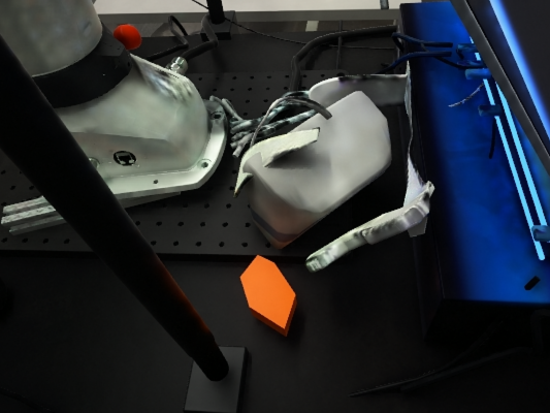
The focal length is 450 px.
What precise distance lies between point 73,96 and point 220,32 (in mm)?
367

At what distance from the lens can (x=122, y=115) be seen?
1.482ft

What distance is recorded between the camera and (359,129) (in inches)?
17.55

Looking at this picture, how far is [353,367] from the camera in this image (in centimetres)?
41.0

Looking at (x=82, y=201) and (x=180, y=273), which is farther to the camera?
(x=180, y=273)

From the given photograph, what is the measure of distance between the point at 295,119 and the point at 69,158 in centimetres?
39.5

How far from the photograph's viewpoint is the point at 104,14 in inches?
41.49

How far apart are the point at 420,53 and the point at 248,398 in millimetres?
397

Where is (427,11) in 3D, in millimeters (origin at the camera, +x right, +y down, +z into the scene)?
(194, -247, 570)

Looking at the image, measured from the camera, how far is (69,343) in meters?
0.453

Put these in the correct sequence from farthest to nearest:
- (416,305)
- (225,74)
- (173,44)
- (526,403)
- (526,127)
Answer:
(173,44)
(225,74)
(416,305)
(526,403)
(526,127)

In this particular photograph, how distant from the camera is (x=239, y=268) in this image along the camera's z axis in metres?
0.484

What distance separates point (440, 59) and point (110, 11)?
850 millimetres

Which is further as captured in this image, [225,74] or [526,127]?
[225,74]

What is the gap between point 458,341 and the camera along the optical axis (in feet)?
1.334

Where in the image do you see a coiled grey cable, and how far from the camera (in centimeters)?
(236, 120), 55.3 centimeters

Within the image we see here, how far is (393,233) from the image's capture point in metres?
0.350

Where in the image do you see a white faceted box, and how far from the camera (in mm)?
[318,184], 412 mm

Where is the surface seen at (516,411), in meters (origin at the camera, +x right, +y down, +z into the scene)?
(0.202, 0.172, 0.375)
